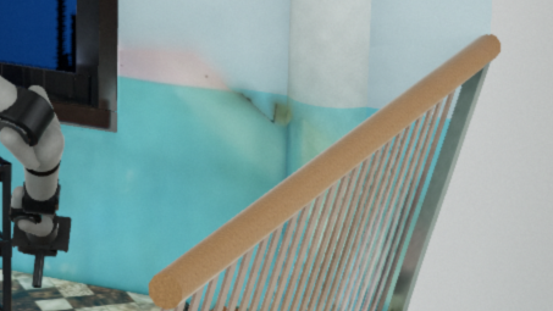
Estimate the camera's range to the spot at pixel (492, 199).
roughly 5.37 metres
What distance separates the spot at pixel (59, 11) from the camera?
roughly 4.77 metres
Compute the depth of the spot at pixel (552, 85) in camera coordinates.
roughly 5.73 metres
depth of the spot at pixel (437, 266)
roughly 5.04 metres
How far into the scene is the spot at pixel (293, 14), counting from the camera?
roughly 4.51 metres
